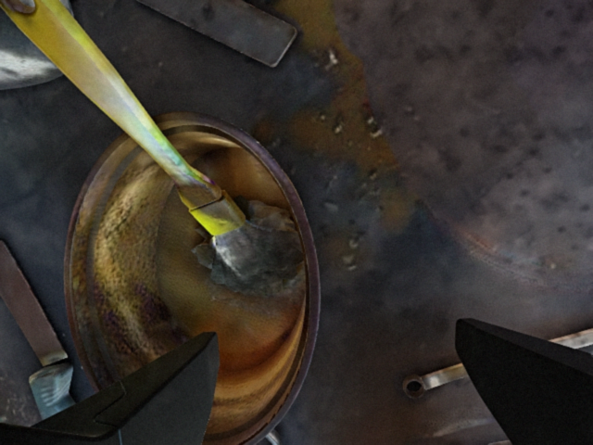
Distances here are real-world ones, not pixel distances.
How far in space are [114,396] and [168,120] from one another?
0.370ft

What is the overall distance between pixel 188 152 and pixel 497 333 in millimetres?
166

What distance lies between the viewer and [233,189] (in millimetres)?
212

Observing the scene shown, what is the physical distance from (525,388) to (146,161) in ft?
0.558

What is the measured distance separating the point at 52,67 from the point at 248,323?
0.188 m

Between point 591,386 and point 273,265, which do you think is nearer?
point 591,386

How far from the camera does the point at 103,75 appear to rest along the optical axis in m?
0.122

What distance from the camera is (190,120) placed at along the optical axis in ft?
0.482

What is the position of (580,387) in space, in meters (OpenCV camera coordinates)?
(0.052, 0.030, 0.066)

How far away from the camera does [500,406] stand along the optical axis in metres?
0.087

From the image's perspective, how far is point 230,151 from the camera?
0.209m

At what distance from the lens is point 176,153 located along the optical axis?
0.155 metres

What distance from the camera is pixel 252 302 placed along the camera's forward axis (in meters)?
0.223

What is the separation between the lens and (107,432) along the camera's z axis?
0.053 metres

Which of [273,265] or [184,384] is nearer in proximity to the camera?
[184,384]

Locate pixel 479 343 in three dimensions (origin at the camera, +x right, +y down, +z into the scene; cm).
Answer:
(4.8, 3.1, 9.4)

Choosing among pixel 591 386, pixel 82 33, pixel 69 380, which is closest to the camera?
pixel 591 386
